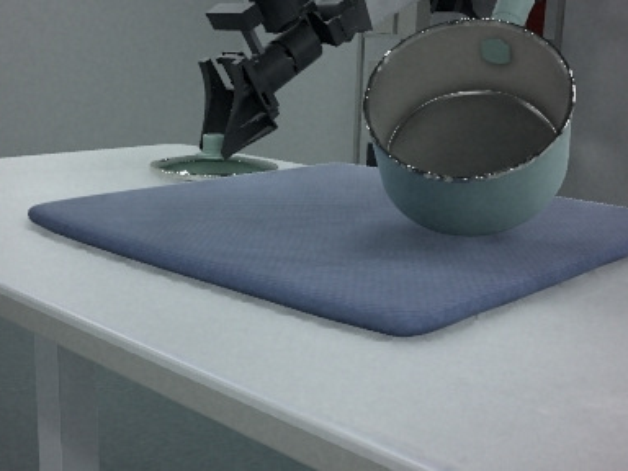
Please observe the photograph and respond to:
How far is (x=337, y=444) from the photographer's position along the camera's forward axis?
395 millimetres

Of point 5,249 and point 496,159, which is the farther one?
point 496,159

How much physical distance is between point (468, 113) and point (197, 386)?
1.434 ft

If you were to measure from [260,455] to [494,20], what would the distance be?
1415 millimetres

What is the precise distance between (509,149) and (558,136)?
10.8 cm

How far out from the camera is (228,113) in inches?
45.38

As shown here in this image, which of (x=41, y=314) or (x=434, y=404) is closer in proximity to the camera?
(x=434, y=404)

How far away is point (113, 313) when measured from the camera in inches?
21.62

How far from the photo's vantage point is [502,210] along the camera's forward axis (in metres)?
0.695

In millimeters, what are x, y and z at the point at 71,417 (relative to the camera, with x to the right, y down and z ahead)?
(-332, 249, 1175)

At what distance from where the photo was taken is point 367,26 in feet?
3.881

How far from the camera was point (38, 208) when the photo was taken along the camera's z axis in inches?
30.86

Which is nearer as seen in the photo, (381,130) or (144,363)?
(144,363)

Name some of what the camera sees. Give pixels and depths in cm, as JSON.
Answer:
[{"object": "blue mat", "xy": [391, 260], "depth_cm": 64.0}, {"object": "green pot", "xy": [435, 139], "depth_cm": 78.7}]

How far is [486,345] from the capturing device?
0.513m

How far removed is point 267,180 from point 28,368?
5.442ft

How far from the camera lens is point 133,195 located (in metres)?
0.856

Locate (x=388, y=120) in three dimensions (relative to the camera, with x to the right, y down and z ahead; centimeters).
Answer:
(6.8, -10.5, 78.4)
